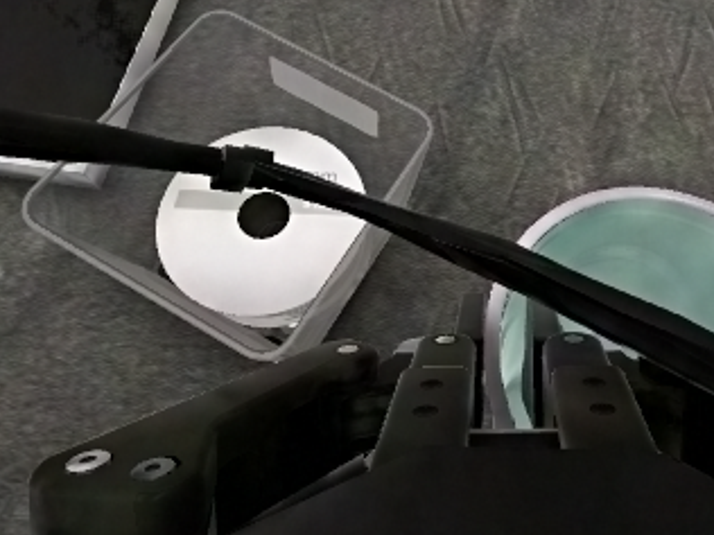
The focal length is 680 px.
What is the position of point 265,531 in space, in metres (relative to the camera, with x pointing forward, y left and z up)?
(0.055, 0.005, -0.018)

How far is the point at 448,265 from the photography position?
31.1cm

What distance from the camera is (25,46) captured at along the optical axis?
0.342m

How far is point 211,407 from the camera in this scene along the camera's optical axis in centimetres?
12.0

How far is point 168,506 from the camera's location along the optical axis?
0.323ft

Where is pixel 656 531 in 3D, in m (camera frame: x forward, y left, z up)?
(0.041, -0.018, -0.016)

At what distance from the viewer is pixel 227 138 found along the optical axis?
0.298 meters

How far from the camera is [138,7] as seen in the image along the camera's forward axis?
344 mm

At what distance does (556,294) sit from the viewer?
83 millimetres

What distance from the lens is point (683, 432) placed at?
0.123 m

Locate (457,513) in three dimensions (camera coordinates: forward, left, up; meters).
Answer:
(0.045, -0.007, -0.015)

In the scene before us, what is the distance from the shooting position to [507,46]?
34.0 centimetres
